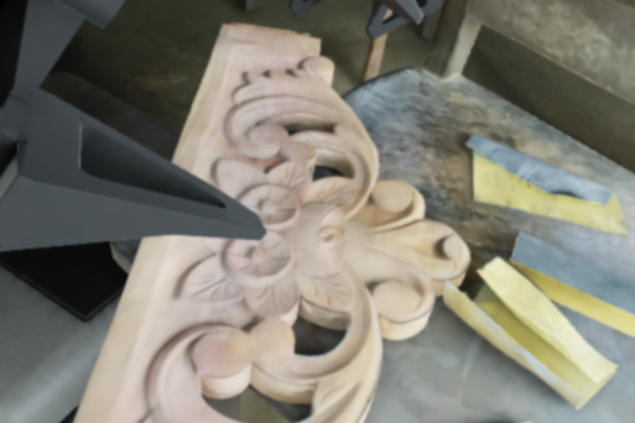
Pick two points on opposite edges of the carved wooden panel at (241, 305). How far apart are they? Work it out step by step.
True size ≈ 17.9 cm
Endpoints: (132, 264), (382, 358)
Size in pixels = √((382 - 132)² + (358 - 264)²) = 267 px
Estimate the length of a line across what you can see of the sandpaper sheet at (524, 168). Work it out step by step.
True size ≈ 14.8 cm
Endpoints: (465, 144), (607, 202)
Size in pixels = √((607 - 465)² + (202 - 144)²) = 153 px
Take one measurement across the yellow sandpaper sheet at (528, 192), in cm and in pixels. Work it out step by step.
True size ≈ 14.9 cm
Endpoints: (472, 175), (624, 221)
Size in pixels = √((624 - 472)² + (221 - 175)²) = 159 px
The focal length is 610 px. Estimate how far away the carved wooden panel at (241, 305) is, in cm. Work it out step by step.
Distance from the camera = focal length · true size / size in pixels = 610 · 17.9 / 267 = 40.9 cm
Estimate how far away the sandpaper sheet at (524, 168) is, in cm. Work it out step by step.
Distance from the camera = focal length · true size / size in pixels = 610 · 14.8 / 153 = 59.0 cm
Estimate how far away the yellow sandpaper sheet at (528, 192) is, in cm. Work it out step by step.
Distance from the camera = focal length · true size / size in pixels = 610 · 14.9 / 159 = 57.2 cm
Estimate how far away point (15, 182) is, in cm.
13.2
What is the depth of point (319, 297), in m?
0.423
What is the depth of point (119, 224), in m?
0.154
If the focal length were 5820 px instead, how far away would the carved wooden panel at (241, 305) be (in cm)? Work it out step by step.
Distance from the camera = focal length · true size / size in pixels = 5820 · 17.9 / 267 = 390.2 cm
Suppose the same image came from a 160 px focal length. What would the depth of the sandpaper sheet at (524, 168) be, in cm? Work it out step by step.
Distance from the camera = focal length · true size / size in pixels = 160 · 14.8 / 153 = 15.5 cm
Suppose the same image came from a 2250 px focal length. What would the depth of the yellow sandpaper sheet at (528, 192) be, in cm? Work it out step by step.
Distance from the camera = focal length · true size / size in pixels = 2250 · 14.9 / 159 = 210.8 cm
